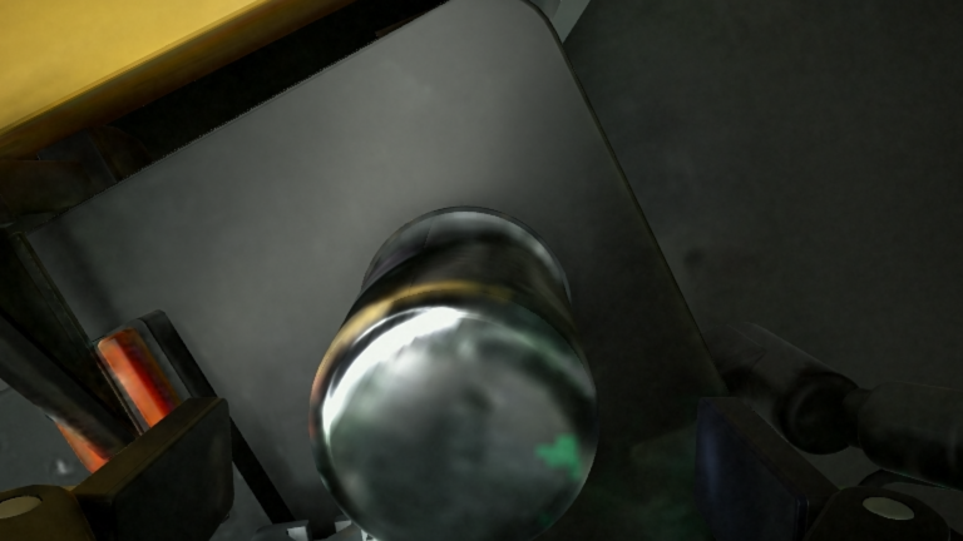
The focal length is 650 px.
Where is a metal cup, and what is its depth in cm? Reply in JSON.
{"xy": [396, 405], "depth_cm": 10.6}
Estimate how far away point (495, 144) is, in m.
0.190
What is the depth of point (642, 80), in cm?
89.8
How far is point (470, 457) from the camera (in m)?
0.108
